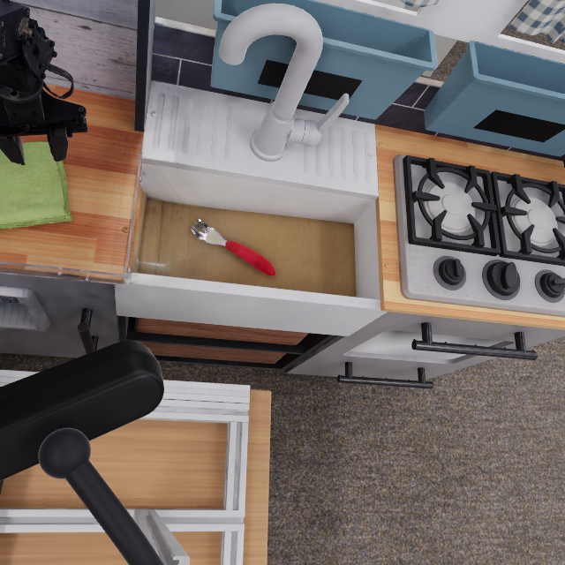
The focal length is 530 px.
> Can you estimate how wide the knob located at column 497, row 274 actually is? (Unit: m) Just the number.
0.041
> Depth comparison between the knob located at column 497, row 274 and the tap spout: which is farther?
knob
